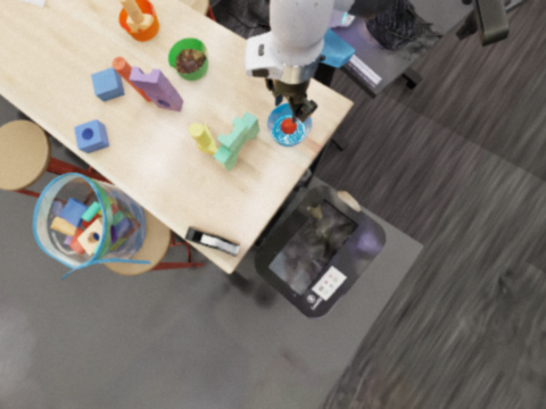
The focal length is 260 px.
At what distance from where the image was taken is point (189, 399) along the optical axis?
1559 mm

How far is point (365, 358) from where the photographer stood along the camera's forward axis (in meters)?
1.562

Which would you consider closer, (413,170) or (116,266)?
(116,266)

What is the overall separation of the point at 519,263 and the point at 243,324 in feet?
5.456

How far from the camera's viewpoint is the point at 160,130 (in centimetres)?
76.1

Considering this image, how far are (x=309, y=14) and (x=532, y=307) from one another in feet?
6.755

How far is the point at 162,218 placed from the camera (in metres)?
0.722

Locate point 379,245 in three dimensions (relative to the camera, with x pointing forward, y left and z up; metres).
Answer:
(1.116, -0.440, -0.174)

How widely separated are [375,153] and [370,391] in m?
1.431

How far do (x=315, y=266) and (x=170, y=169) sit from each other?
74.5cm

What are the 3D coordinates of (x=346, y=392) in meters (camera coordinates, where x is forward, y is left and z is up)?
(1.538, -0.420, -1.097)

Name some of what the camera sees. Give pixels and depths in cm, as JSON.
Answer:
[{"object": "clear bag", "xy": [69, 203], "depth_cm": 86.7}, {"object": "green arch block", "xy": [228, 160], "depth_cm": 67.3}, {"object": "blue block", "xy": [80, 130], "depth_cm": 73.0}, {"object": "black waste bin", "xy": [305, 241], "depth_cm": 116.7}, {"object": "small green block", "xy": [238, 136], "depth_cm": 63.5}]

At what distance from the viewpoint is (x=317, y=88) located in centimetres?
76.3

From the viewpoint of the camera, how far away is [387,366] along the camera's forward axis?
155.2 cm

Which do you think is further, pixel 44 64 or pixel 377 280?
pixel 377 280

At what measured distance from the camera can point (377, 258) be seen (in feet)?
5.389

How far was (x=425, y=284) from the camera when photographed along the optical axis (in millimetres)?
1609
